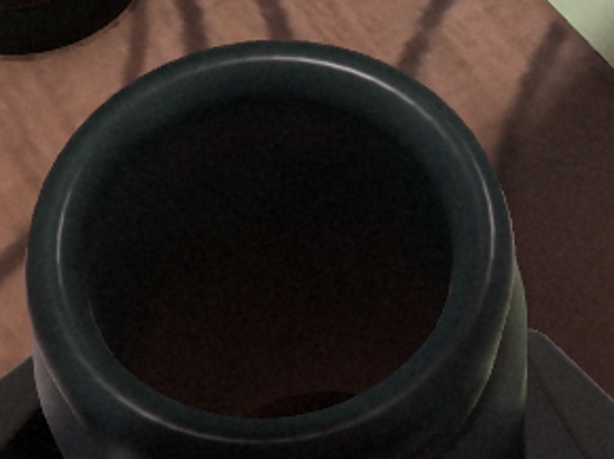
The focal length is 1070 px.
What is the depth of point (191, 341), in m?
0.114
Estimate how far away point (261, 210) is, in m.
0.092
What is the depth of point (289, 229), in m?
0.097
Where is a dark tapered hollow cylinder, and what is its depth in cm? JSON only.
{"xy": [233, 168], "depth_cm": 8.2}
